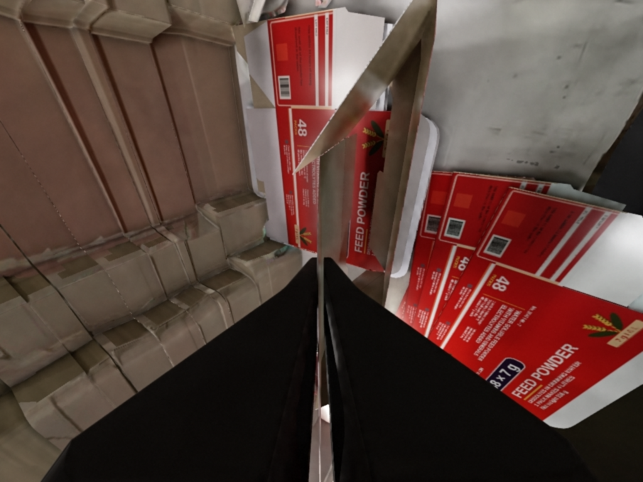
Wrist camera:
[request] By how much does the camera's distance to the flattened red box seen at x=451, y=251 exceed its distance to the open cardboard box seen at x=408, y=77?
[reply] The flattened red box seen at x=451, y=251 is farther by 0.103 m.
[request] nearer the camera? the spot at pixel x=15, y=34 or the spot at pixel x=43, y=332
[reply] The spot at pixel x=15, y=34 is closer.
[request] Along the viewing direction, how far away is the spot at pixel x=20, y=88?
[reply] Close to 0.219 m.
[request] Looking at this photo, what's the depth of the spot at pixel x=238, y=218?
[reply] It's roughly 0.403 m from the lens.
[request] How far into the scene is the spot at pixel x=443, y=314, counting from the camera?
[reply] 0.354 m from the camera.
[request] Checking: how far is the flattened red box seen at x=451, y=251 from the open cardboard box seen at x=408, y=77?
[reply] About 0.207 m, straight-line.
[request] distance from camera to the spot at pixel x=374, y=150?
[reply] 0.292 m or so.
[request] Taking depth into account, what's the distance between the spot at pixel x=374, y=150 and the spot at pixel x=238, y=218?
[reply] approx 0.244 m
